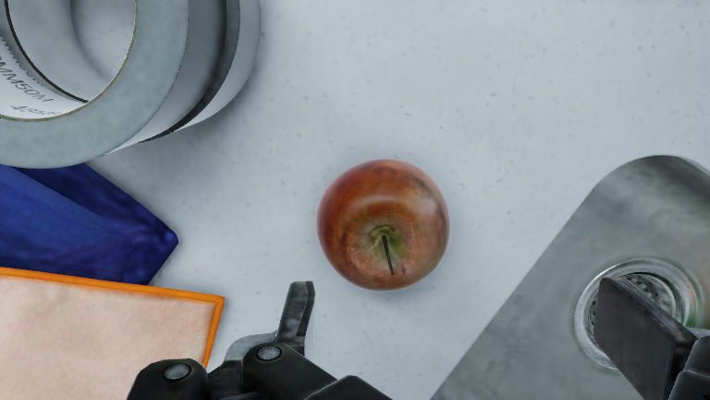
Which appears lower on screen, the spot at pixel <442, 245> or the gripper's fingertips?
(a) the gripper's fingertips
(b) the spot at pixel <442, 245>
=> a
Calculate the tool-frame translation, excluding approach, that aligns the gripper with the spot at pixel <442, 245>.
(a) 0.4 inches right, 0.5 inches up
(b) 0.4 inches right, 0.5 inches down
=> b
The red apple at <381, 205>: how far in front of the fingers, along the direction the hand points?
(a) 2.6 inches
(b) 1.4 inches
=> a
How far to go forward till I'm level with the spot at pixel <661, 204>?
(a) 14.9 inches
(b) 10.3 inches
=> b
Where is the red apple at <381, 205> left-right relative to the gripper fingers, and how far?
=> 0.7 inches left
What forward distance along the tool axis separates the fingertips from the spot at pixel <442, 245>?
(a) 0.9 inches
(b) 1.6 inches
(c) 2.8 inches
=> c
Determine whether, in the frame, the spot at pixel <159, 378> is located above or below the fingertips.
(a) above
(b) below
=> b
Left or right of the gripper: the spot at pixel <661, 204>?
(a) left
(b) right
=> b
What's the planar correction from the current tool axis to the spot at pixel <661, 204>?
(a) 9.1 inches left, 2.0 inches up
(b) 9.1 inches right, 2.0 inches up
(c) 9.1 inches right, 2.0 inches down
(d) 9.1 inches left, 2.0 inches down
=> c
